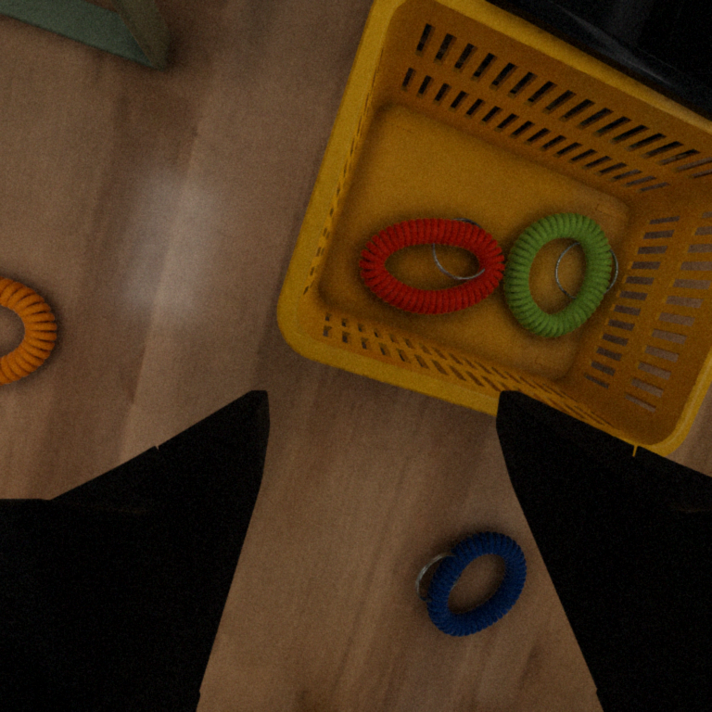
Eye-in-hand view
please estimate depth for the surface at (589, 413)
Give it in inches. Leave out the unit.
8
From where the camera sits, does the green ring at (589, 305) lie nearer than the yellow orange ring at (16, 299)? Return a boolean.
False
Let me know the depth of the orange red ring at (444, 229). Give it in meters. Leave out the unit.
0.21
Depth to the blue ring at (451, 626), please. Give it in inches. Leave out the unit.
9
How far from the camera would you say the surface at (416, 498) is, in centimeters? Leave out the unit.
23
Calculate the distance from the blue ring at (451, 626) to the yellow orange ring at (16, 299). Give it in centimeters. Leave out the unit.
24
